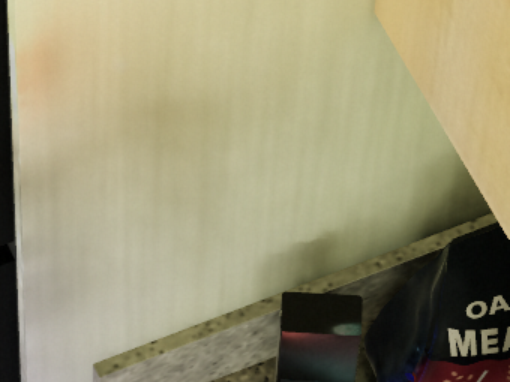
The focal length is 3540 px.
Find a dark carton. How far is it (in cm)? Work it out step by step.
Position in the image: (315, 355)
Endpoints: (277, 352), (358, 359)
Size in the image = √((358 − 277)² + (359 − 352)²) = 81 px
Real size ≈ 8.6 cm
Distance from the camera = focal length × real size / size in the image = 3540 × 8.6 / 81 = 375.9 cm
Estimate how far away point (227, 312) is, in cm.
385.9
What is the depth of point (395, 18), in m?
3.422
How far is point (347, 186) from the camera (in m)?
3.741
